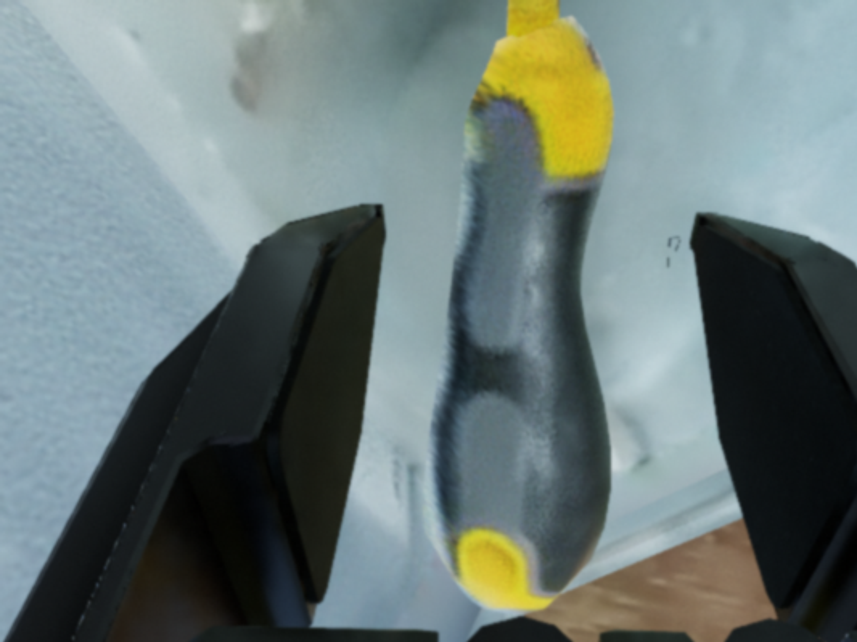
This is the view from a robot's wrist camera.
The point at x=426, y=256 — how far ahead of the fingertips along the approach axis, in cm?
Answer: 2.1 centimetres.
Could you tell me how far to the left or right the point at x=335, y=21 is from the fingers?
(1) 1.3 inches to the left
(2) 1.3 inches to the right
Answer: (1)
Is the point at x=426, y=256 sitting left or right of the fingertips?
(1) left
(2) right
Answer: (1)
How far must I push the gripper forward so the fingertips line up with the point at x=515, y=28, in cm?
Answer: 1.6 centimetres.
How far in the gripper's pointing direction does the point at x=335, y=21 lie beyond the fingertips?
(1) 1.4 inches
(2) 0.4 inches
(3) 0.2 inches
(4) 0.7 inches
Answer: (1)
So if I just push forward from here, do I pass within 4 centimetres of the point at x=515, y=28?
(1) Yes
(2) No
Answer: (1)
